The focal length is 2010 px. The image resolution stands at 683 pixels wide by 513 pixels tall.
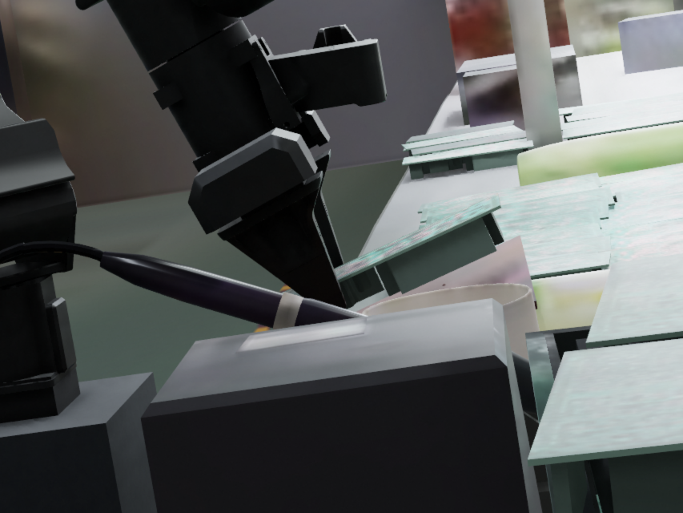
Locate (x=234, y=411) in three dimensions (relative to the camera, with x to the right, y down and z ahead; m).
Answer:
(-0.037, 0.053, 0.692)

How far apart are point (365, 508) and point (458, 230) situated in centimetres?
36.9

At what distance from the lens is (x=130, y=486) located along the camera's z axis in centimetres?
118.2

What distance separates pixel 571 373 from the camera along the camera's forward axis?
0.520 metres

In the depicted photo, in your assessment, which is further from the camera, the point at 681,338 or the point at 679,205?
the point at 679,205

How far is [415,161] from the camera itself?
2.157 m

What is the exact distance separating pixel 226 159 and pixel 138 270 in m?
0.165

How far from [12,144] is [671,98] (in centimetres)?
131.0

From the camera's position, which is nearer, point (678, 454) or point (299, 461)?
point (678, 454)

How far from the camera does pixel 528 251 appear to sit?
53.47 inches

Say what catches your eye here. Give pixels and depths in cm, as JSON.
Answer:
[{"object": "green circuit board", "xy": [431, 263], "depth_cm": 104.7}, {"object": "dark purple rod", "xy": [291, 314], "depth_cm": 82.9}]

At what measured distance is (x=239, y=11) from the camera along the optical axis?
1.014 meters

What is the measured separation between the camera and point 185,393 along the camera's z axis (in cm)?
70.4

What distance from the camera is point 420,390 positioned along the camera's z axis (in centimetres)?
68.5

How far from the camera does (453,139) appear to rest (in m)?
2.282

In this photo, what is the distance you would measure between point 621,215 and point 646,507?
106.0 cm

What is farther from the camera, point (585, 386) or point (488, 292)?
point (488, 292)

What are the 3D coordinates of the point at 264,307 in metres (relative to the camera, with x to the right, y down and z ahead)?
(-0.032, 0.021, 0.830)
